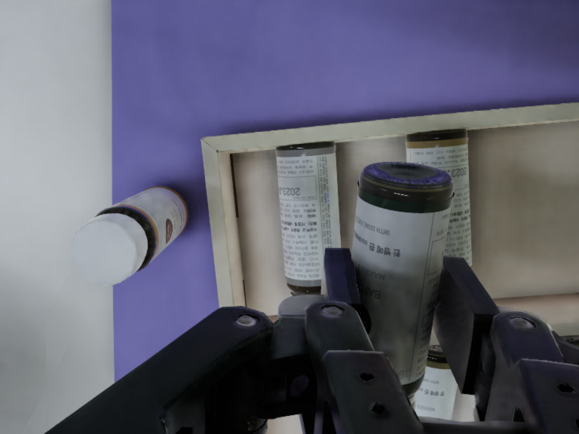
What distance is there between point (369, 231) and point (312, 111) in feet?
0.371

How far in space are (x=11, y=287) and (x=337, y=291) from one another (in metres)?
0.188

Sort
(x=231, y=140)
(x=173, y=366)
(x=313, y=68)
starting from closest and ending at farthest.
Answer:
(x=173, y=366), (x=231, y=140), (x=313, y=68)

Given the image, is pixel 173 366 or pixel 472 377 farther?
pixel 472 377

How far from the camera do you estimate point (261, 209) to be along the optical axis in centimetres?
25.6

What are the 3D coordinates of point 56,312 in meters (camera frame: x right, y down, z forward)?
(-0.107, 0.044, 0.270)

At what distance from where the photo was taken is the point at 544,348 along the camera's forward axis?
0.380 ft

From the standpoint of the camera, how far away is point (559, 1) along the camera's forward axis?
240 millimetres

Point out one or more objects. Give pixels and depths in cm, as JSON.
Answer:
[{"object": "orange banded white vial", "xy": [168, 206], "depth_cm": 22.9}]

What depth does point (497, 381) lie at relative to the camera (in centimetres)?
11.7

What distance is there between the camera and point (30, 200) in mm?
261

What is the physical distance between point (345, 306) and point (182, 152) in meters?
0.147

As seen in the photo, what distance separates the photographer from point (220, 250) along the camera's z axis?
0.233 metres

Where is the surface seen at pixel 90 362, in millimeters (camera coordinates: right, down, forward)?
(-93, 68, 274)

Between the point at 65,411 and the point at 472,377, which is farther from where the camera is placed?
the point at 65,411

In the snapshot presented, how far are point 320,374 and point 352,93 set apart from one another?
0.165 meters

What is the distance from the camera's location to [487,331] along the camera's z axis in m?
0.134

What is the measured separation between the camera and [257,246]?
0.849ft
